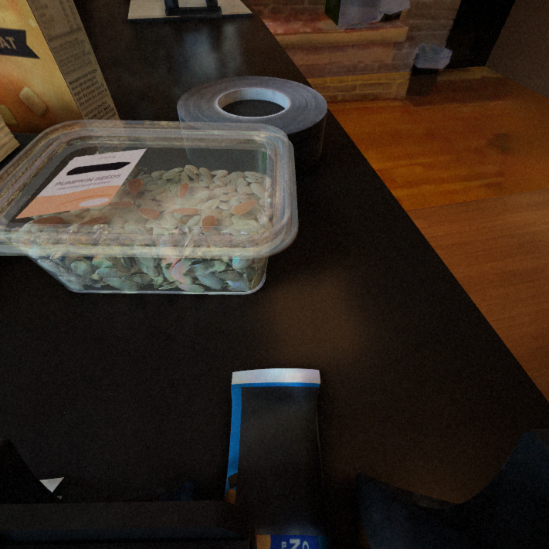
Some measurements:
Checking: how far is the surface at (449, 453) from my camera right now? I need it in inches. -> Somewhere near 5.9 in.
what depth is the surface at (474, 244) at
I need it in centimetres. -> 130.2 cm or so.
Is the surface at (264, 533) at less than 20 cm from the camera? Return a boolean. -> true
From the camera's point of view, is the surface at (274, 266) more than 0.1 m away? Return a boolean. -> true
